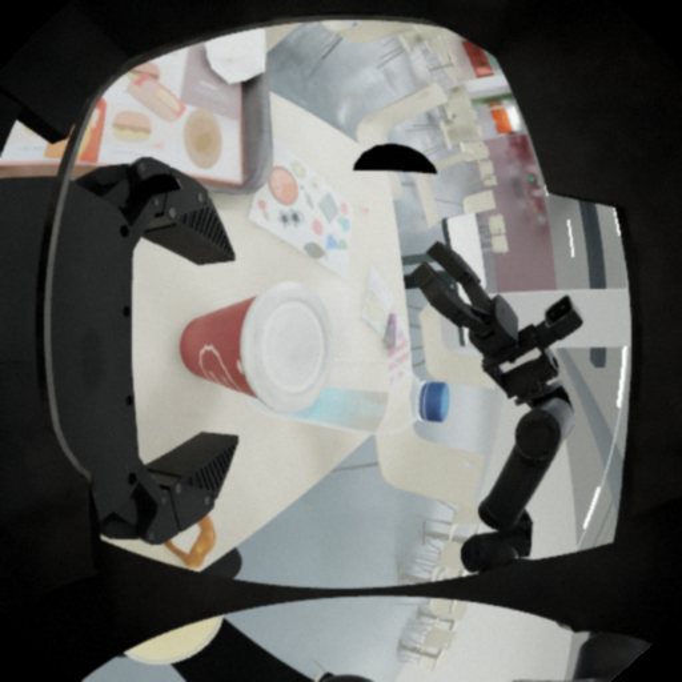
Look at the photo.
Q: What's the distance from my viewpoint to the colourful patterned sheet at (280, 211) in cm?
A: 35.7
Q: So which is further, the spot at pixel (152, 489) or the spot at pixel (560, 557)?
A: spot at pixel (152, 489)
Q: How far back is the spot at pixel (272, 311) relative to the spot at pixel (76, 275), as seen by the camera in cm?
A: 14.0
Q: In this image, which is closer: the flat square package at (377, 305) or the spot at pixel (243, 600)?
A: spot at pixel (243, 600)
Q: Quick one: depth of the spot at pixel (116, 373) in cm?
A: 6.2
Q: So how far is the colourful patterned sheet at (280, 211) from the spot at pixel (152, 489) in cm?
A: 35.1
